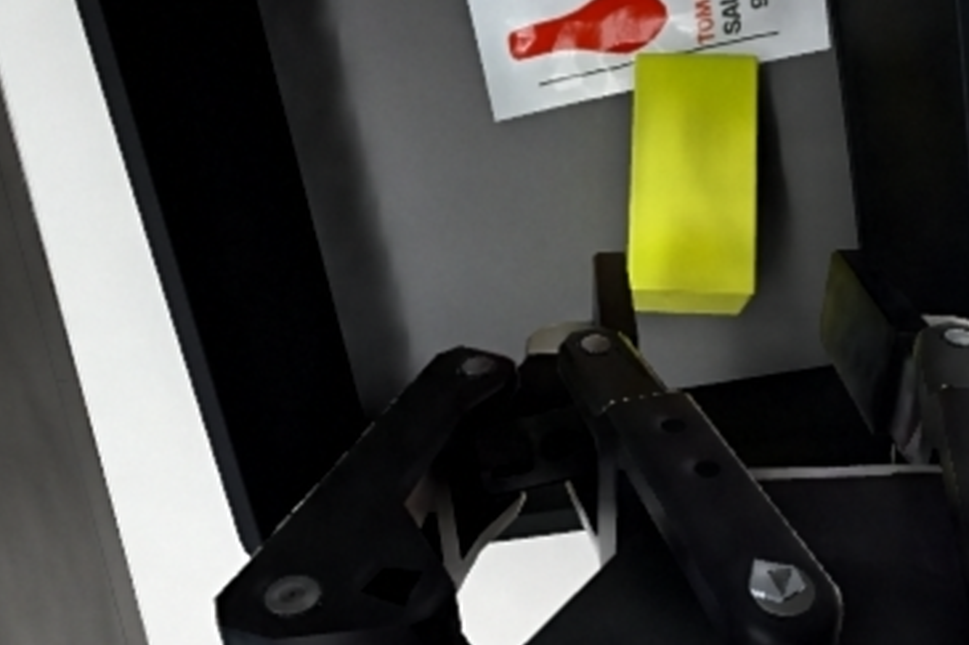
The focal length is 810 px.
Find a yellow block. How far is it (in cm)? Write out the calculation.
Location: (667, 226)
Endpoints: (691, 312), (695, 53)
Apparent span = sqrt((695 - 691)^2 + (312 - 53)^2) = 259 px
Actual span ≈ 6.3 cm
Depth = focal length * actual span / apparent span = 810 * 6.3 / 259 = 19.7 cm
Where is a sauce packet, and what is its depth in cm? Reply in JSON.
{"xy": [588, 27], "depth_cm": 19.8}
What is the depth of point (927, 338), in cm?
12.7
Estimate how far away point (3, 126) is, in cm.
108.6
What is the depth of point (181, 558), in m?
0.249
